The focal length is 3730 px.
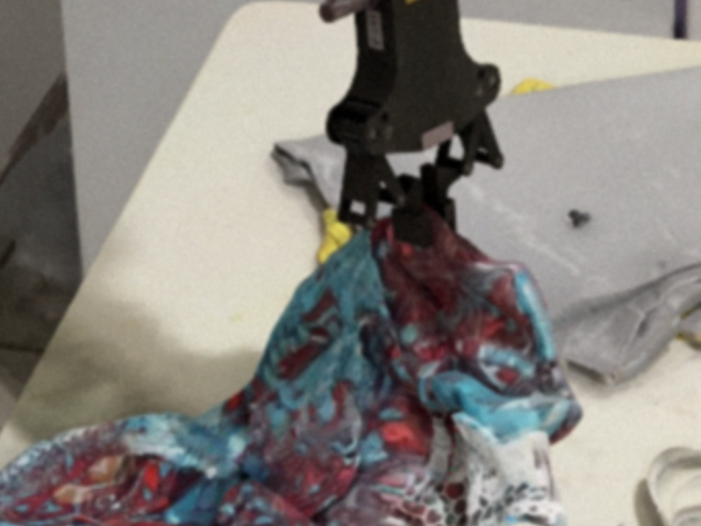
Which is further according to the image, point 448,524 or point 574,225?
point 574,225

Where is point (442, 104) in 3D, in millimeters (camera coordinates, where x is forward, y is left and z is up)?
(1690, -42, 72)

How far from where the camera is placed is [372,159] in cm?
167.2

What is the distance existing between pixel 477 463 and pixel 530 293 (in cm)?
8.4

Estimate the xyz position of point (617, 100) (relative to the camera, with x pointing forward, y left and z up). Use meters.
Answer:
(2.098, -0.150, 0.092)

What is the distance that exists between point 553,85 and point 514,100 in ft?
0.118

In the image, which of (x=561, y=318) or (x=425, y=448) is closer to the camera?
(x=425, y=448)

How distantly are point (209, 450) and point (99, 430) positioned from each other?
0.062 metres

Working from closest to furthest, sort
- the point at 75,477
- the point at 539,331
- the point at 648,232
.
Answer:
the point at 539,331, the point at 75,477, the point at 648,232

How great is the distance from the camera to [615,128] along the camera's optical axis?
81.82 inches

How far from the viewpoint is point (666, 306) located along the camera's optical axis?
1905 mm

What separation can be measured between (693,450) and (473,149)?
0.686 ft

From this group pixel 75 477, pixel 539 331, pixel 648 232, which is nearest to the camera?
pixel 539 331

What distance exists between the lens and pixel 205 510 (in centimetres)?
179.0

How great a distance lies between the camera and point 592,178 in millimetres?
2031

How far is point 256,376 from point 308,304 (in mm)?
47

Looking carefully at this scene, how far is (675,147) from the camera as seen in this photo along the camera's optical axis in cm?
205.1

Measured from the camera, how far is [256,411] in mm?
1800

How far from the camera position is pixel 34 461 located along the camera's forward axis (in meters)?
1.823

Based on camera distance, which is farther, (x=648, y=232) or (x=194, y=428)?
(x=648, y=232)

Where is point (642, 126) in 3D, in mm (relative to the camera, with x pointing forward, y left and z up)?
(2078, -163, 76)

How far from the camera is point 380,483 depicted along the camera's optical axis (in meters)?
1.753
